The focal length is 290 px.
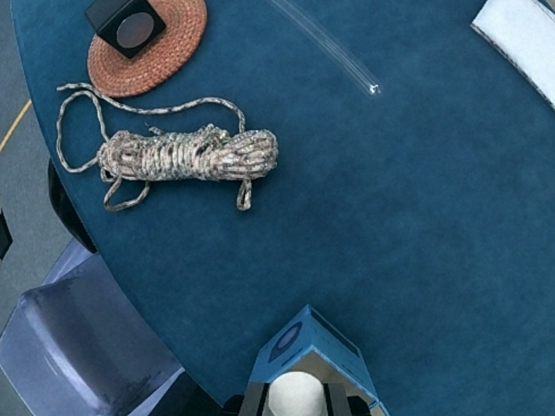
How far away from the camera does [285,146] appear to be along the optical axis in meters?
0.260

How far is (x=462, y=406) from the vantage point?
236 millimetres

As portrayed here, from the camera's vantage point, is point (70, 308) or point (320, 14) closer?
point (320, 14)

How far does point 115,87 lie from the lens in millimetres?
269

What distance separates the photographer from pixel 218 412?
431 millimetres

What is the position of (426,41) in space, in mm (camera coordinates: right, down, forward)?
(154, -181, 249)

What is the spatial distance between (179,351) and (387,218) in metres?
0.246

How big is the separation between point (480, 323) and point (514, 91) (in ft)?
0.875

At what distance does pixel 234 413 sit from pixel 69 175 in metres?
0.328

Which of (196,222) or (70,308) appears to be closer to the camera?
(196,222)

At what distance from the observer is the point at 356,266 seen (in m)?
0.252

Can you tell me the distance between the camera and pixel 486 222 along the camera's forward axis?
0.789ft

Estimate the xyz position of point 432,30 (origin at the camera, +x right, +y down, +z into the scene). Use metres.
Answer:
(0.165, -0.200, 0.248)

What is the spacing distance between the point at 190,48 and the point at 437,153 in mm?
269

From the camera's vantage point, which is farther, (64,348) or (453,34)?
(64,348)

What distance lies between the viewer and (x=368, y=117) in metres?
0.254

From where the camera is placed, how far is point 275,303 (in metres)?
0.259
